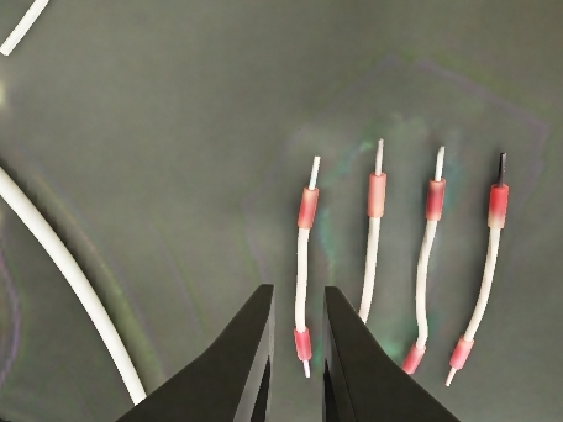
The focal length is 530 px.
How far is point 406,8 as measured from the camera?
107 mm

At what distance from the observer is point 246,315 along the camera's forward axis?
94mm

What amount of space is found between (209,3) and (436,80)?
0.051 meters

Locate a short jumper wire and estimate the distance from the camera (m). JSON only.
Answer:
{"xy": [305, 206], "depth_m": 0.127}

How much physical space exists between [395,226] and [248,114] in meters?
0.047

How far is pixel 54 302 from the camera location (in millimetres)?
151

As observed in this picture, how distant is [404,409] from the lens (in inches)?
2.53

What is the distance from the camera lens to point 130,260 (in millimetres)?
142

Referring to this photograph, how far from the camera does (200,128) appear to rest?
0.400ft

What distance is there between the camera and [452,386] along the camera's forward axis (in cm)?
16.2

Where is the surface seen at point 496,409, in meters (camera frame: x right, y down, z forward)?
(0.068, 0.063, 0.167)

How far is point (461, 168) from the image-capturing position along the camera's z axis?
0.124m

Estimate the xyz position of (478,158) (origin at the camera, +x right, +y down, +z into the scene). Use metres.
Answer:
(0.046, -0.012, 0.123)

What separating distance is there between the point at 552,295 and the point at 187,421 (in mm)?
117

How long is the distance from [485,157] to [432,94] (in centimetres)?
2.1
